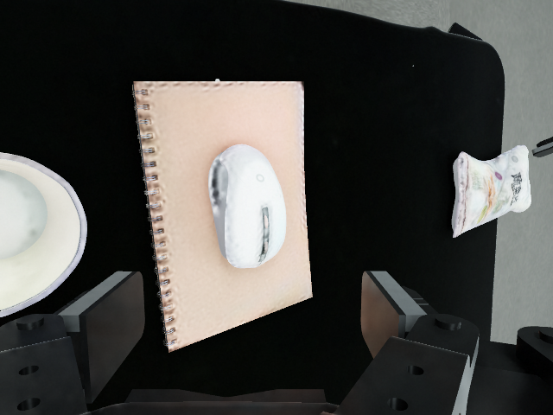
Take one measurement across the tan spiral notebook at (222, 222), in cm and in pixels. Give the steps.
Real size ≈ 20.7 cm
Opposite edges: (217, 81), (227, 329)
Size in pixels = √((227 − 217)² + (329 − 81)²) = 248 px
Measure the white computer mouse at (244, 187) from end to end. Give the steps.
Real size ≈ 9.9 cm
Opposite edges: (236, 145), (259, 265)
Size in pixels = √((259 − 236)² + (265 − 145)²) = 122 px
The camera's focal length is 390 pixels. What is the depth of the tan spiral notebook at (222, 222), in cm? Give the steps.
Depth = focal length × real size ÷ size in pixels = 390 × 20.7 ÷ 248 = 32.6 cm
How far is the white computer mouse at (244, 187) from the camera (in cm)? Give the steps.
Depth = focal length × real size ÷ size in pixels = 390 × 9.9 ÷ 122 = 31.6 cm
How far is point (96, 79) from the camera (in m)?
0.27
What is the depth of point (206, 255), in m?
0.32
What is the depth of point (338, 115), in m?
0.39
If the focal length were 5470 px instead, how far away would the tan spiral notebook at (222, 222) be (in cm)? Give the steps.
Depth = focal length × real size ÷ size in pixels = 5470 × 20.7 ÷ 248 = 456.6 cm
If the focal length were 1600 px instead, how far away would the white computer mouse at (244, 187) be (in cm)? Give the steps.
Depth = focal length × real size ÷ size in pixels = 1600 × 9.9 ÷ 122 = 129.8 cm
